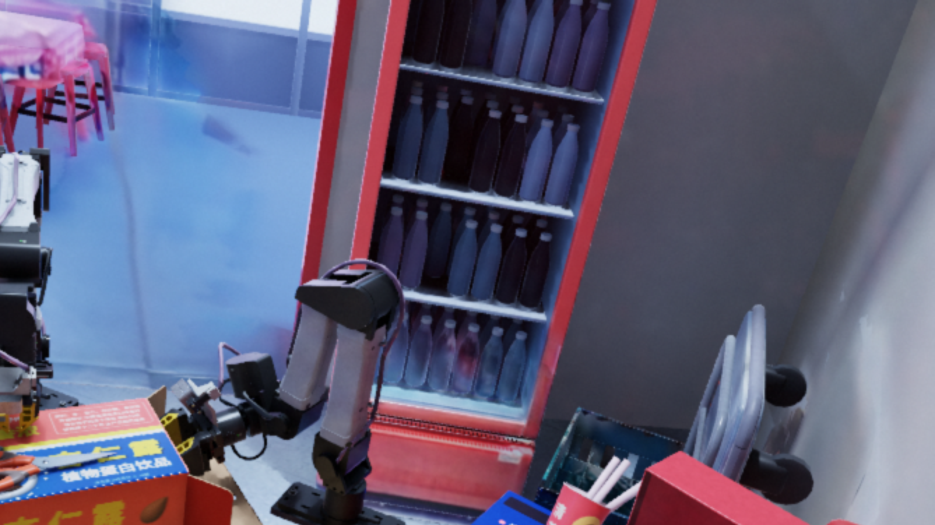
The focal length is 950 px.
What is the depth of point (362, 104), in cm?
285.2
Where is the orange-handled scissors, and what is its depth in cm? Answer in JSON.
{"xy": [7, 476], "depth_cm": 124.6}
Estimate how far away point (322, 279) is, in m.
1.37
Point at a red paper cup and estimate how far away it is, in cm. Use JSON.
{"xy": [569, 521], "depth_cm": 196.8}
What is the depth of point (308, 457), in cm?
298.3
